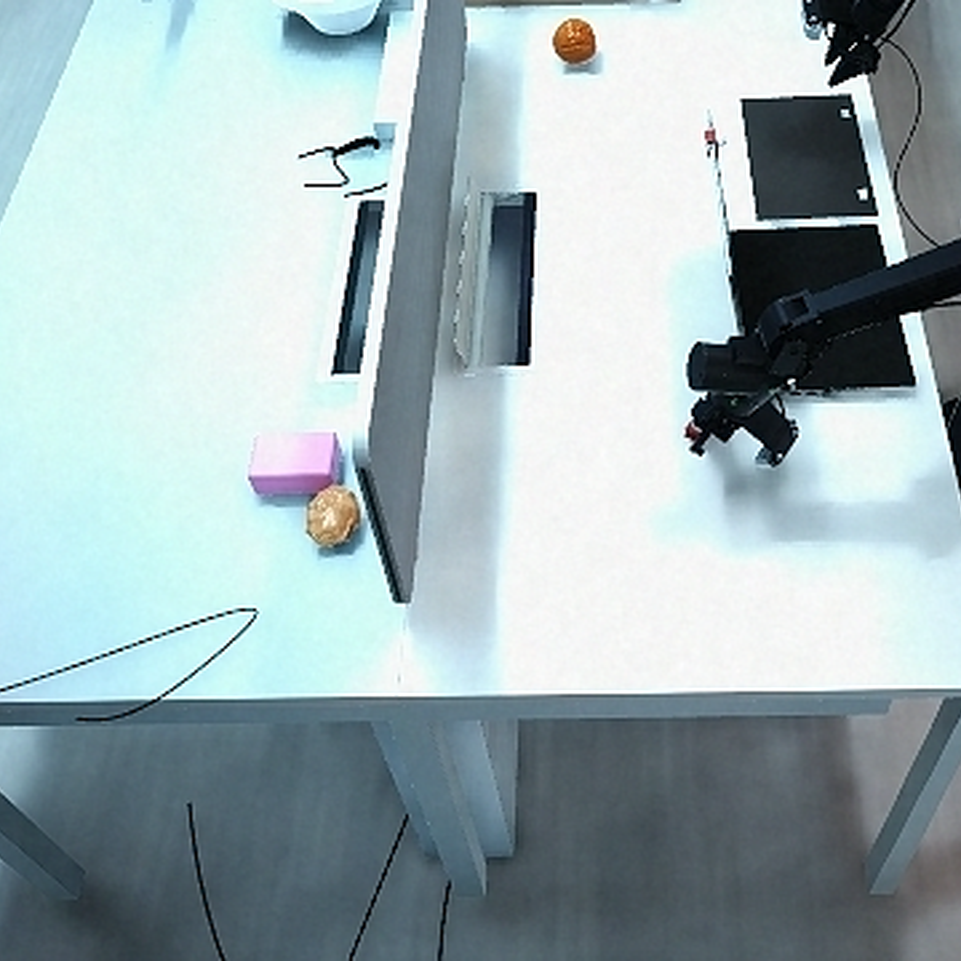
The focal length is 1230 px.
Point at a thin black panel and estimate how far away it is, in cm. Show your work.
Location: (818, 164)
Edges: (747, 162), (864, 152)
Size in pixels = √((864 - 747)² + (162 - 152)²) = 117 px
Actual size ≈ 18.8 cm
Distance = focal length × actual size / size in pixels = 1230 × 18.8 / 117 = 197.6 cm
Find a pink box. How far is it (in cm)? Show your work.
Location: (300, 468)
Edges: (250, 463), (339, 463)
Size in pixels = 339 - 250 = 89 px
Actual size ≈ 11.5 cm
Distance = focal length × actual size / size in pixels = 1230 × 11.5 / 89 = 158.9 cm
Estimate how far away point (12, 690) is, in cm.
147.2
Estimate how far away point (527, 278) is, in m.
1.85
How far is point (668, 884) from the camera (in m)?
2.04
